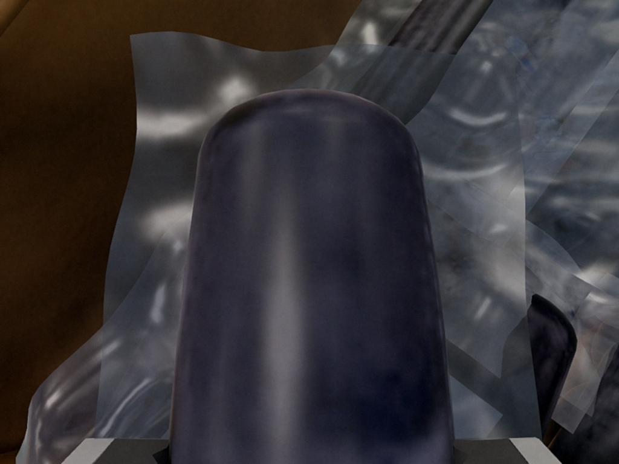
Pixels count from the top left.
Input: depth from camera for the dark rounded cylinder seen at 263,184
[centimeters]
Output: 7.4
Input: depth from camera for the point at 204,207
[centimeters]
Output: 8.1
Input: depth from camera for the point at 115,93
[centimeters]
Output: 12.3
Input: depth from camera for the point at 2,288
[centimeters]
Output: 13.0
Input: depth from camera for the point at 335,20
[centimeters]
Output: 18.6
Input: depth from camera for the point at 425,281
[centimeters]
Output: 7.8
